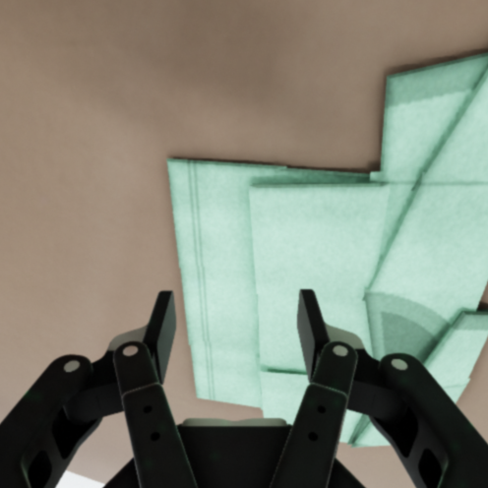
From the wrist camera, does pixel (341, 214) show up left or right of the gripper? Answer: Right.
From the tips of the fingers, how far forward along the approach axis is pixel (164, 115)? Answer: Approximately 0.091 m.
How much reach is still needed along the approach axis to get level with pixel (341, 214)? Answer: Approximately 0.064 m.
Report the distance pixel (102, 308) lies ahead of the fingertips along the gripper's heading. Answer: Approximately 0.123 m.
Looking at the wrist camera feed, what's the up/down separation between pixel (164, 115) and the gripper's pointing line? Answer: Up: 0.071 m.
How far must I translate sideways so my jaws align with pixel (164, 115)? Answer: Left: 0.043 m.
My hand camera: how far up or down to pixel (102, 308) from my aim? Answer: Down: 0.096 m.
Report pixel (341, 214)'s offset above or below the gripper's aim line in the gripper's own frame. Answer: Up: 0.018 m.
